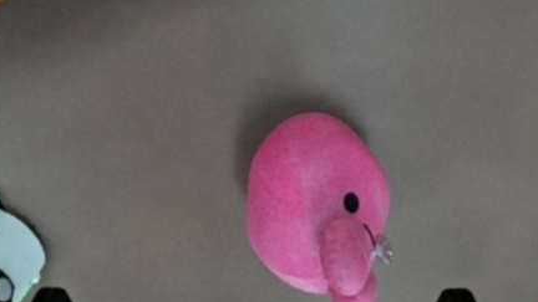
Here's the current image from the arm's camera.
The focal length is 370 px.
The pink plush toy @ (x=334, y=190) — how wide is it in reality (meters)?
Looks like 0.167 meters.

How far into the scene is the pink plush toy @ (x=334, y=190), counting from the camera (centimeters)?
Around 32.1 centimeters.

